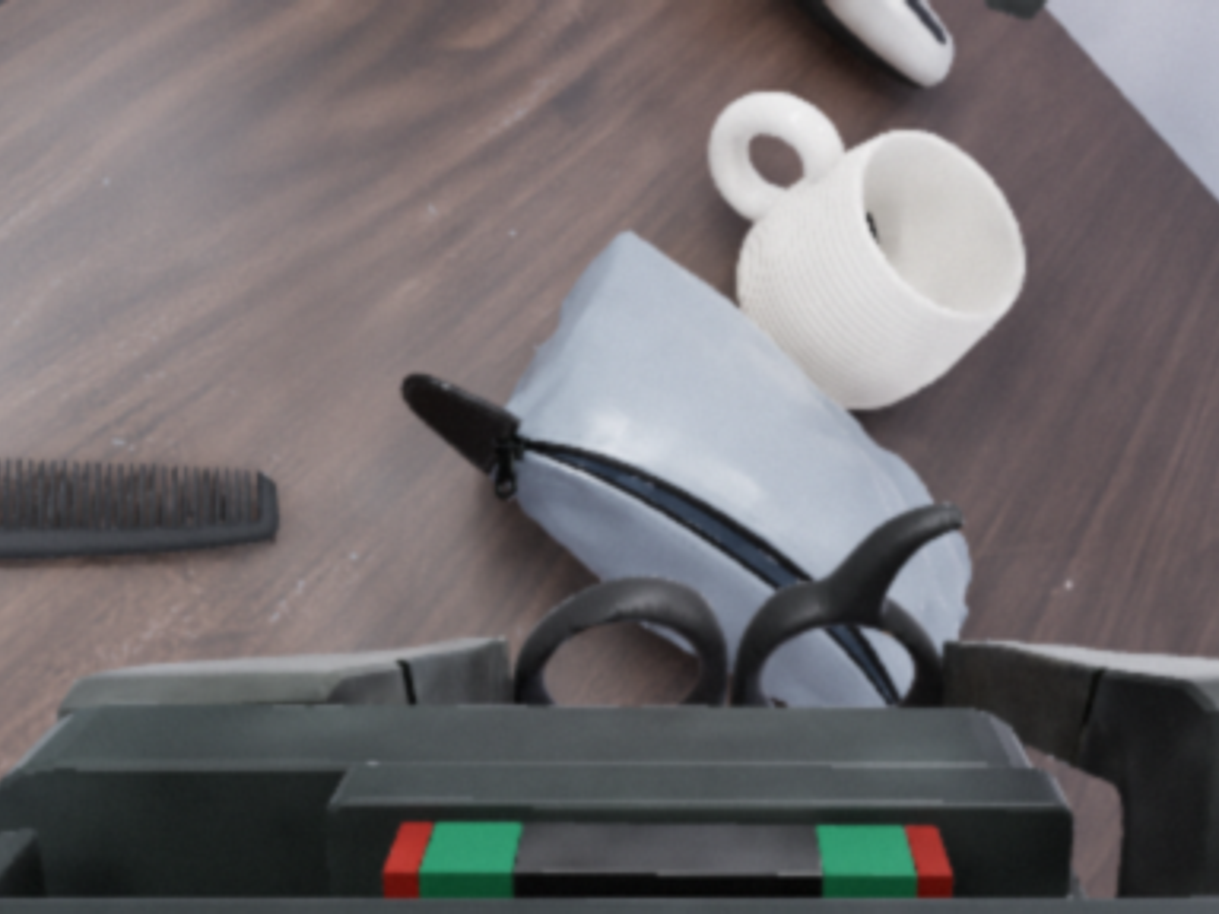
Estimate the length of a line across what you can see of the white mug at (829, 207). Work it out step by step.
Real size ≈ 12.2 cm
Edge pixels: (730, 107), (970, 348)
Size in the image = √((970 − 730)² + (348 − 107)²) = 340 px
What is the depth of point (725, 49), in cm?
57.6
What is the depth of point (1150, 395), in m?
0.64
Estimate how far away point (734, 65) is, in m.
0.58
